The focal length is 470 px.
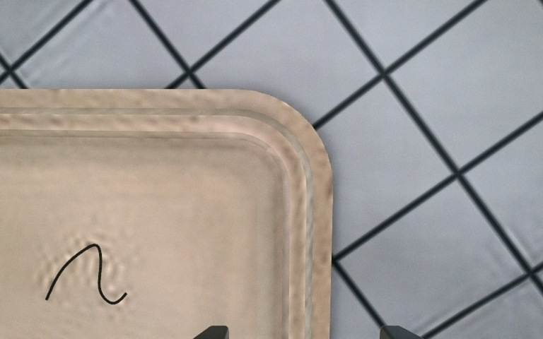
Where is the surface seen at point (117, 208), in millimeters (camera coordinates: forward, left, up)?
(147, 49, -12)

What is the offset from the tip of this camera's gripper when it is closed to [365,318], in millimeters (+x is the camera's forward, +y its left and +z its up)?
(48, -24, -8)

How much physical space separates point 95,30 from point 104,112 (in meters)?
0.027

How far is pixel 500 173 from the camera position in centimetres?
14.2

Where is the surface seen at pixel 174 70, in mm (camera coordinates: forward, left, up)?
(149, 31, 32)

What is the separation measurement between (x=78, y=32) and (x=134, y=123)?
0.036m

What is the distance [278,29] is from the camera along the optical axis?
0.144m

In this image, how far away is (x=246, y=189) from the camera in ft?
0.464

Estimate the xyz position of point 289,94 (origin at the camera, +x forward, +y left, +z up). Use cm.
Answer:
(14.6, -0.6, 2.4)

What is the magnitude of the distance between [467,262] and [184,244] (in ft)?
0.292

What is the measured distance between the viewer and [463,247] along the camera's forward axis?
0.146 metres

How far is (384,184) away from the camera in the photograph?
14.7 centimetres

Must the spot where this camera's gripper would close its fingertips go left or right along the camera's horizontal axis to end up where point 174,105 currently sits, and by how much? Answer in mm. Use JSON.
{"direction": "left", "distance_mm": 38}

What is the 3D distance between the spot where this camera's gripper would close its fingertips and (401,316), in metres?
0.059

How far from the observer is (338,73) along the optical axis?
0.143 meters

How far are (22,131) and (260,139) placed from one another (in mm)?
77

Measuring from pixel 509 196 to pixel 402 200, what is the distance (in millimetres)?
32

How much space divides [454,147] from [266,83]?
61 mm

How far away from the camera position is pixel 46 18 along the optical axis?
15.1cm

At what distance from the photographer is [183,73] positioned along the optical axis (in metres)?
0.149

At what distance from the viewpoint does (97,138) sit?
15.0cm
